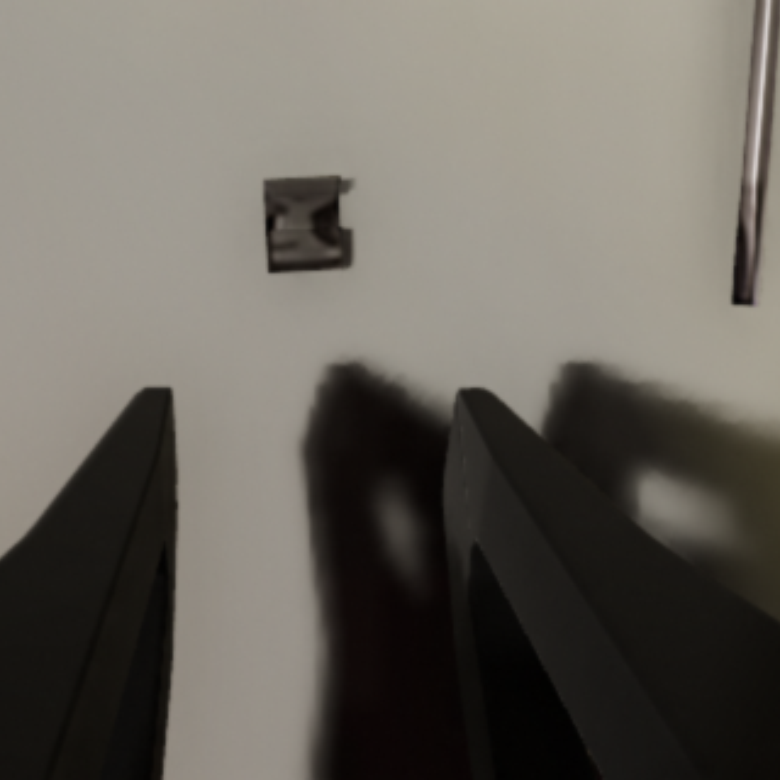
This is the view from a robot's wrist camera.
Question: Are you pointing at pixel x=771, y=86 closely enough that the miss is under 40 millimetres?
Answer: no

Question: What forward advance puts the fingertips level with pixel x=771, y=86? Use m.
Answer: 0.050 metres

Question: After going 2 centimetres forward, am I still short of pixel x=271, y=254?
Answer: yes

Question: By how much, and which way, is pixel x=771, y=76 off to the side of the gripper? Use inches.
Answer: right by 2.3 inches

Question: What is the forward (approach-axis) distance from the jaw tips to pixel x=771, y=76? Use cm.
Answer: 5.1 centimetres

